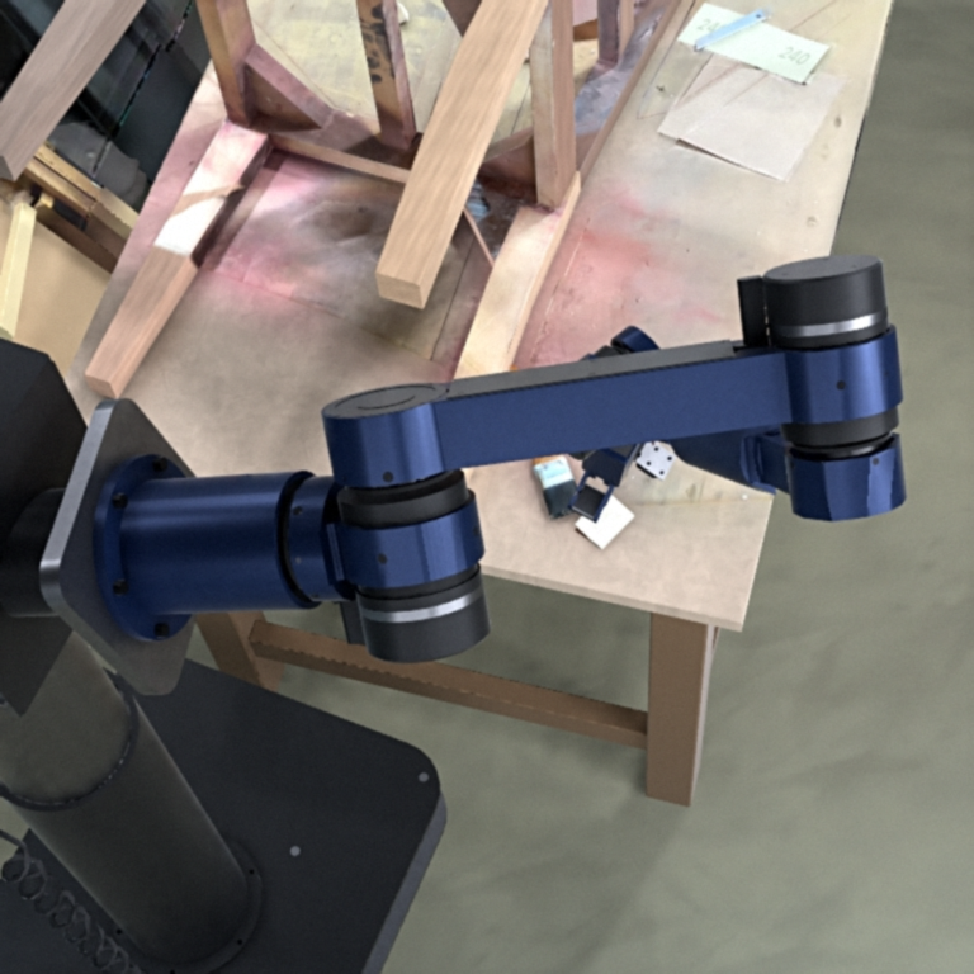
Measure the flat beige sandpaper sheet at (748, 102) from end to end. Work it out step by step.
Real size: about 17.4 cm
Edges: (689, 79), (816, 129)
Size in the image = sqrt((816 - 689)^2 + (129 - 79)^2) = 136 px
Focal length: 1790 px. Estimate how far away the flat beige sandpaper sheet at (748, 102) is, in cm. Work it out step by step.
Distance = focal length * real size / size in the image = 1790 * 17.4 / 136 = 229.0 cm
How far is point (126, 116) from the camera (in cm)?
323.0
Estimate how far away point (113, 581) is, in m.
1.196
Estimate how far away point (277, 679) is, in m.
2.819
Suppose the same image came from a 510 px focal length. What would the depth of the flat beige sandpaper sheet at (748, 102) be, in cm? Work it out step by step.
Distance = focal length * real size / size in the image = 510 * 17.4 / 136 = 65.2 cm
